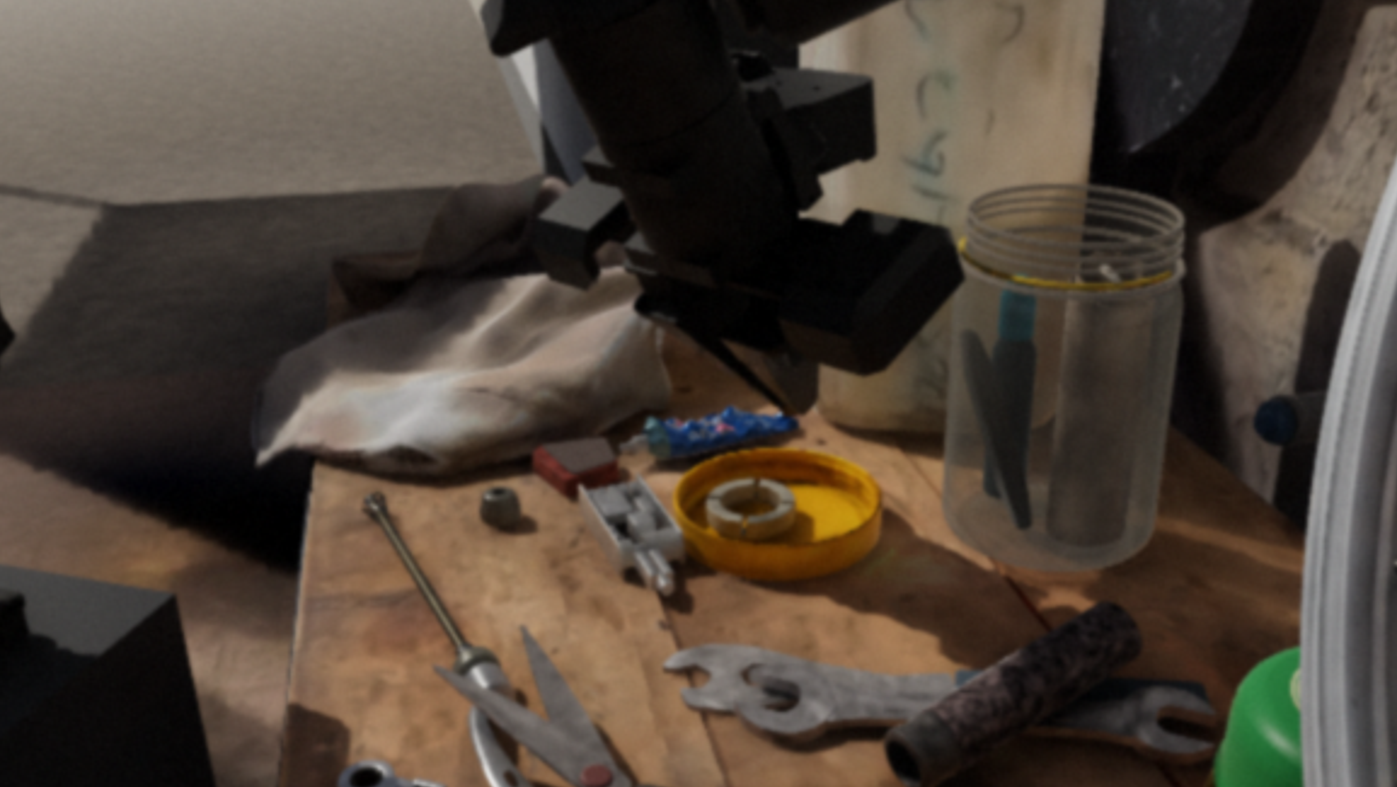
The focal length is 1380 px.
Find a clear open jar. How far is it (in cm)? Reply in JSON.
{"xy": [1085, 362], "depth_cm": 53.0}
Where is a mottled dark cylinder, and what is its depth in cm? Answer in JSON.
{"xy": [1015, 693], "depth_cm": 45.5}
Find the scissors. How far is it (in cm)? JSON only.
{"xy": [562, 749], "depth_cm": 43.8}
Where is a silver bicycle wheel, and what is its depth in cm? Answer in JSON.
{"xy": [1347, 667], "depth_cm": 30.1}
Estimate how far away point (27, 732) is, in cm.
50.3
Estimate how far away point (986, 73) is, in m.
0.608
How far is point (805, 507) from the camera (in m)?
0.625
